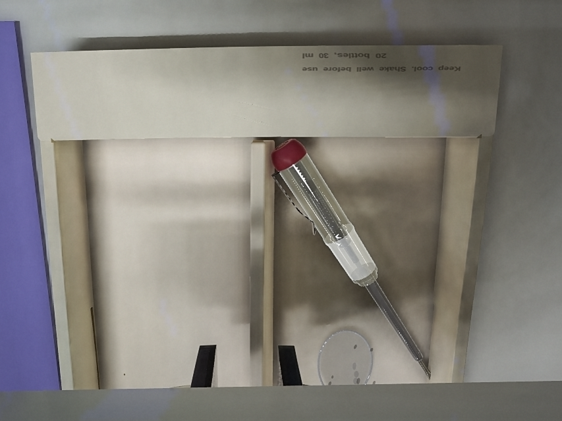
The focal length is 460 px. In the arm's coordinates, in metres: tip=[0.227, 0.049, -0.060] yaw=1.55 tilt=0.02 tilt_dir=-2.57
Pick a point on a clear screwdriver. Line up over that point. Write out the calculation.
Clear screwdriver: pixel (321, 200)
Spot straight below the gripper: (247, 325)
Offset right in the image ≈ 0.033 m
Offset up in the image ≈ 0.066 m
Image right, in the arm's axes = (cos(yaw), sin(yaw)) = (cos(1.55), sin(1.55)) = (0.021, 1.000)
Image up, in the arm's axes = (-sin(yaw), cos(yaw)) = (-1.000, 0.021)
Move = offset right × image right + offset up × image up = 0.033 × (0.021, 1.000) + 0.066 × (-1.000, 0.021) = (-0.065, 0.034) m
Goal = tip + move = (0.227, 0.049) + (-0.065, 0.034) = (0.162, 0.083) m
Length of the move = √((-0.065)² + 0.034²) = 0.073 m
Lined up already (within 0.02 m)? 0.073 ≥ 0.02, so no
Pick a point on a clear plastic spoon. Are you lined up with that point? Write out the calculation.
Clear plastic spoon: pixel (342, 365)
Spot straight below the gripper: (247, 325)
Offset right in the image ≈ 0.047 m
Offset up in the image ≈ -0.020 m
Image right, in the arm's axes = (cos(yaw), sin(yaw)) = (cos(1.55), sin(1.55)) = (0.021, 1.000)
Image up, in the arm's axes = (-sin(yaw), cos(yaw)) = (-1.000, 0.021)
Move = offset right × image right + offset up × image up = 0.047 × (0.021, 1.000) + (-0.020) × (-1.000, 0.021) = (0.021, 0.047) m
Goal = tip + move = (0.227, 0.049) + (0.021, 0.047) = (0.248, 0.096) m
Length of the move = √(0.021² + 0.047²) = 0.051 m
Lined up (within 0.02 m)? 0.051 ≥ 0.02, so no
